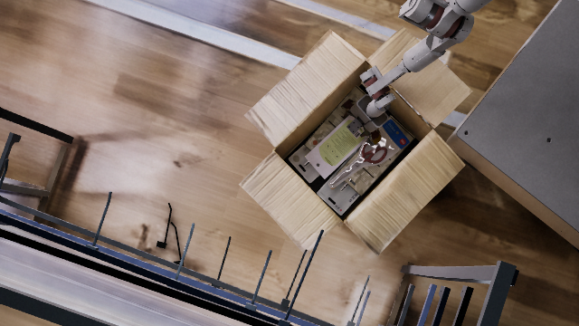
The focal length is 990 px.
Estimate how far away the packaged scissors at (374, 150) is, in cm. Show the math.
Physical size ~ 24.7 cm
Opposite edges: (329, 187), (400, 130)
Apparent size = sqrt((400 - 329)**2 + (187 - 130)**2) = 91 px
Depth = focal length * physical size / apparent size = 990 * 24.7 / 91 = 268.7 cm
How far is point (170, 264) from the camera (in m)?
2.306
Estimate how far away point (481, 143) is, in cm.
235.8
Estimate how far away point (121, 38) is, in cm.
282.2
